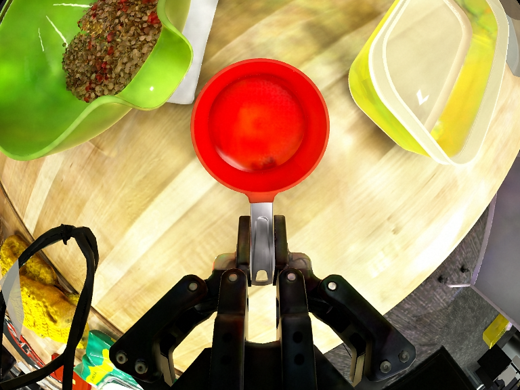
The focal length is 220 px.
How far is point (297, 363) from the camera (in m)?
0.062
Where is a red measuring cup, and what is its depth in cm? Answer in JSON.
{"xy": [258, 142], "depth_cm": 14.4}
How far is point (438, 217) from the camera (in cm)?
19.4
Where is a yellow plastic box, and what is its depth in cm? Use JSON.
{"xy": [427, 47], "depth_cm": 14.3}
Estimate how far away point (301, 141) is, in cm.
14.5
